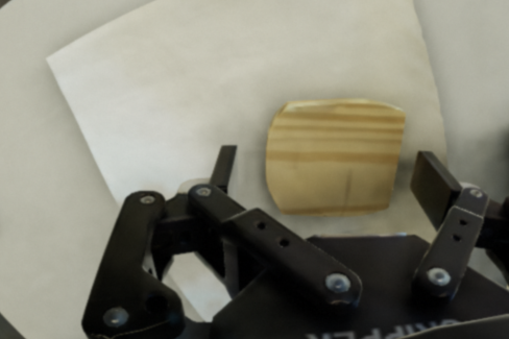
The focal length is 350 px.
Is the spot at (482, 37) on the left or right of the gripper as seen in the photo?

It's right for the spot at (482, 37).

Is the spot at (33, 309) on the left or right of the gripper as seen in the photo?

It's left for the spot at (33, 309).

Does the hand have to go higher or lower in its camera image to point at the spot at (33, 309)?

Head down to aim at the spot at (33, 309).

Guess how far the spot at (33, 309) is from the lens. In m, please.

I'd say 0.241 meters.

What forward distance along the tool axis separates the fingertips from the spot at (482, 37)? In m, please.

Approximately 0.007 meters.

Compute the up-down displacement of the spot at (482, 37) from the gripper's pointing axis in the gripper's own frame. In m, please.

That's 0.063 meters up, gripper frame.

